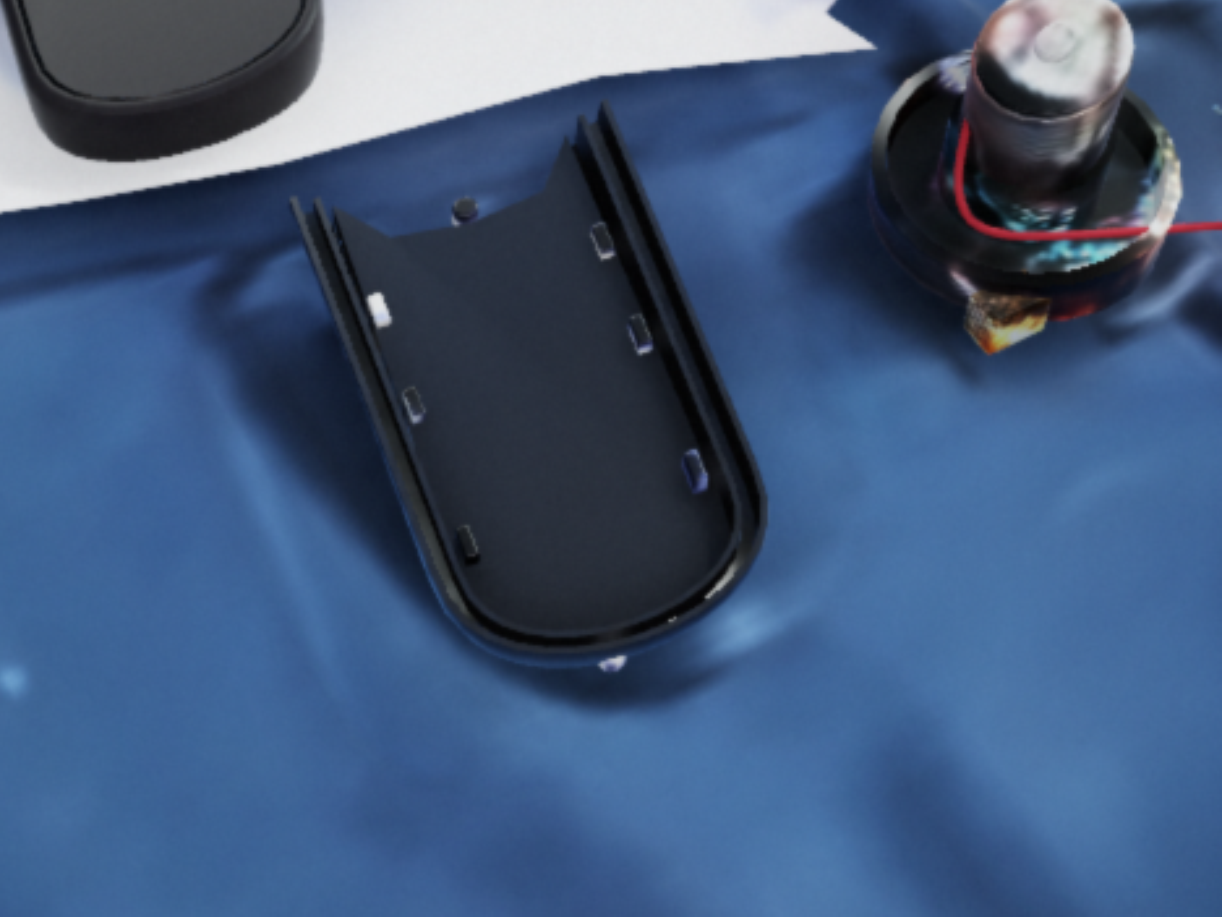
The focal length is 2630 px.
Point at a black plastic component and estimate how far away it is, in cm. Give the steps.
Position in the image: (500, 401)
Edge pixels: (384, 460), (704, 339)
Apparent span = √((704 − 384)² + (460 − 339)²) = 342 px
Real span ≈ 5.7 cm
Distance from the camera = focal length × real span / apparent span = 2630 × 5.7 / 342 = 43.8 cm
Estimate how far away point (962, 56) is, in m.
0.466
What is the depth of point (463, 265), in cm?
44.9
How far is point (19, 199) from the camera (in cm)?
46.0
